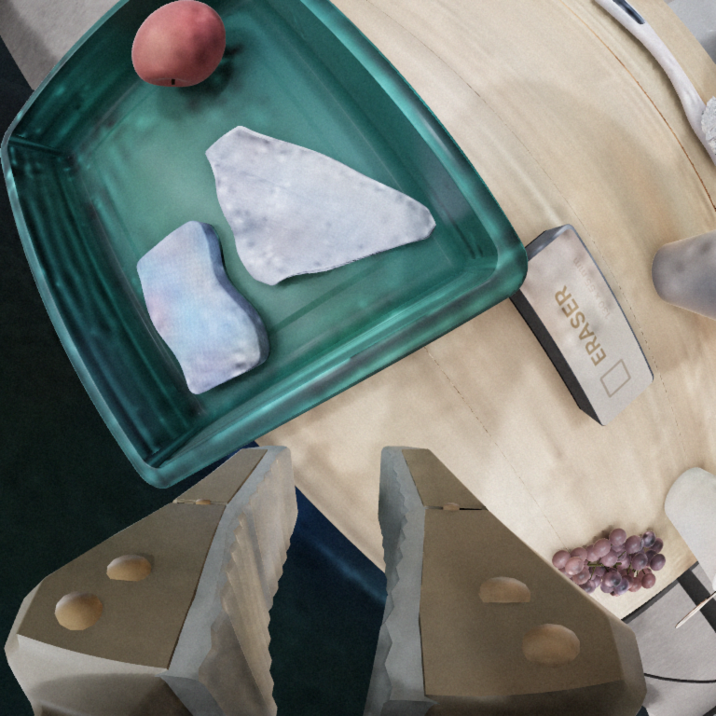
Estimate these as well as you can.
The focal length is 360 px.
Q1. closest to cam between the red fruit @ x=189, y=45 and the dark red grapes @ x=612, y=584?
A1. The red fruit.

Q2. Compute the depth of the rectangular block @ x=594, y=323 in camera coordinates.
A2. 19 centimetres.

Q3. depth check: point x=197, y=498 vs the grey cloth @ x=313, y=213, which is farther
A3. The grey cloth @ x=313, y=213.

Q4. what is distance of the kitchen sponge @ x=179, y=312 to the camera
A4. 23 centimetres.

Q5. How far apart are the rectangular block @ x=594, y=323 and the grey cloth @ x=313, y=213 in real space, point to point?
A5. 19 centimetres.

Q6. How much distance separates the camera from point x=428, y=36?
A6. 19 centimetres.

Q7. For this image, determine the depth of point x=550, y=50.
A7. 18 centimetres.

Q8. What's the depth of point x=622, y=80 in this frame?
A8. 18 centimetres.

